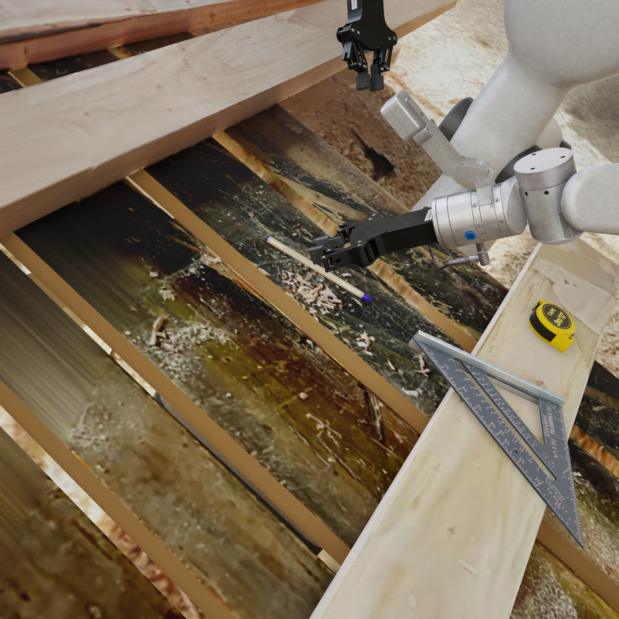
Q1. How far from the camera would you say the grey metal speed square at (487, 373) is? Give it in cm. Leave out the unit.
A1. 87.8

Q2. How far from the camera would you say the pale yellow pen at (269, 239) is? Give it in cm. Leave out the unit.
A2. 97.1

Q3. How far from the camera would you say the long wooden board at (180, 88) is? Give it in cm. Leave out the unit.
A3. 106.6

